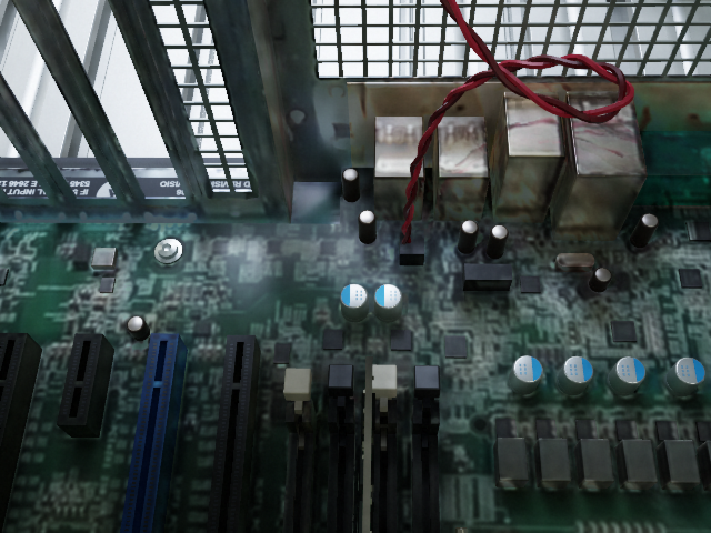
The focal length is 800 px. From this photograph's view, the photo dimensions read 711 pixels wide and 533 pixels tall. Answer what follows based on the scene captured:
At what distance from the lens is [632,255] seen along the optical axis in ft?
0.757

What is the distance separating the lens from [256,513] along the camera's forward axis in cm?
20.0

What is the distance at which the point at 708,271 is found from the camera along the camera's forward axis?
228 mm

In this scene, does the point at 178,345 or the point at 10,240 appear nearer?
the point at 178,345

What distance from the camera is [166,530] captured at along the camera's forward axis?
0.651 ft

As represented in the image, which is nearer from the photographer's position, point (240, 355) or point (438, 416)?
point (438, 416)

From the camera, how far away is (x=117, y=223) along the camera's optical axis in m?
0.241

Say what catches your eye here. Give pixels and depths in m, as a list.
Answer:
- ram stick (368, 436): 0.153 m

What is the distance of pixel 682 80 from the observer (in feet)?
0.703

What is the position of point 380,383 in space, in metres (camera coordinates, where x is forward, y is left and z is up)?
(0.192, -0.006, -0.028)

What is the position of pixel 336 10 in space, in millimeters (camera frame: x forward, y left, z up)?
(195, 5, 62)

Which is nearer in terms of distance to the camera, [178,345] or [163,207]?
[178,345]

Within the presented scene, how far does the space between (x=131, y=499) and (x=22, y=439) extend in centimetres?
4.0

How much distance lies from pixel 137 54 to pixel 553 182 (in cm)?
11.2

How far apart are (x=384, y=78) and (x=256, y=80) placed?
4.3 centimetres

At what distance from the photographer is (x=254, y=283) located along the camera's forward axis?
0.230 m

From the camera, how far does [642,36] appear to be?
296 millimetres

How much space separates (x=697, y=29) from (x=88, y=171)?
223mm
